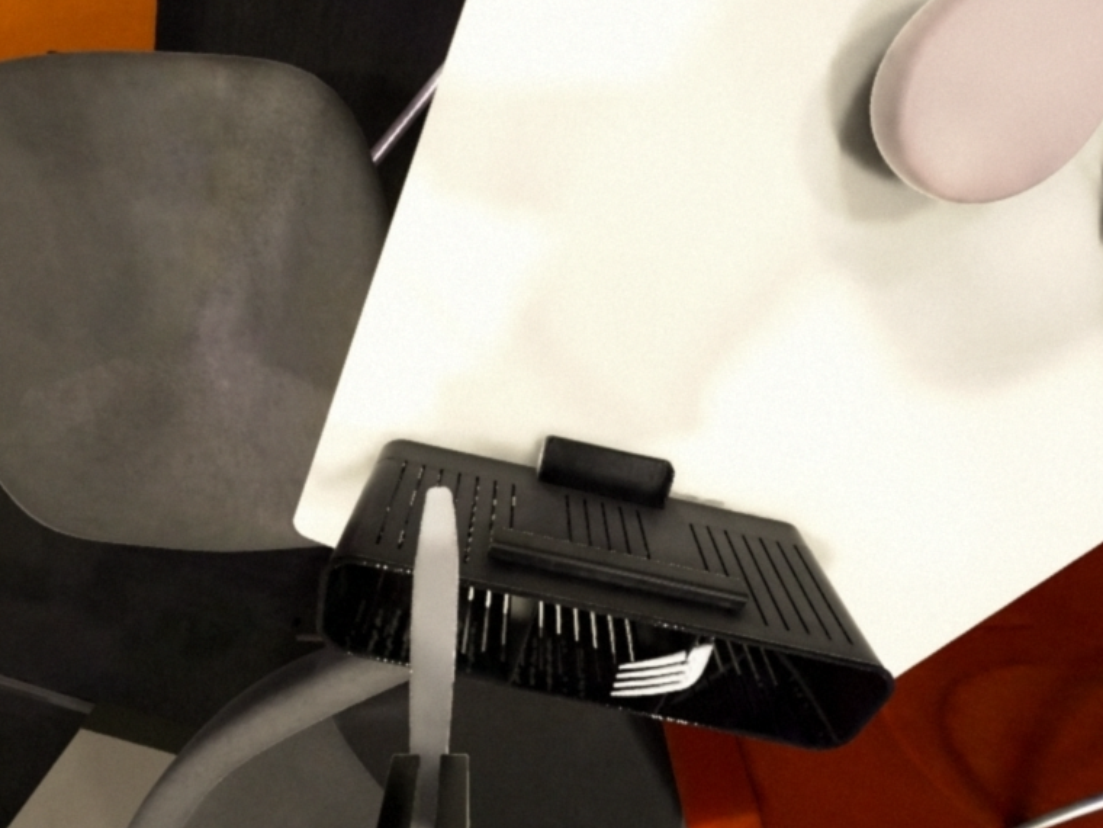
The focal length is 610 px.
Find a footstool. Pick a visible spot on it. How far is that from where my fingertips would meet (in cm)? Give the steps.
Where the fingertips would meet: at (430, 786), depth: about 15.5 cm
Footstool: at (209, 347), depth: about 60.2 cm
Ahead = object depth - fingertip depth = 60.2 - 15.5 = 44.7 cm
Right of the fingertips: about -24.9 cm
Down from the fingertips: about -22.5 cm
Straight-line distance = sqrt(ahead^2 + right^2 + down^2) = sqrt(44.7^2 + (-24.9)^2 + (-22.5)^2) = 55.9 cm
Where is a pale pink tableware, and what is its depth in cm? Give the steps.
Pixel: (945, 115)
Opposite edges: (927, 1), (1078, 152)
Apparent size = sqrt((1078 - 927)^2 + (152 - 1)^2) = 214 px
True size: about 7.8 cm
Distance = focal length * true size / apparent size = 610 * 7.8 / 214 = 22.2 cm
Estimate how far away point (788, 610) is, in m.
0.29
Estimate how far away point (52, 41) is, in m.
0.83
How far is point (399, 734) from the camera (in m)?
0.92
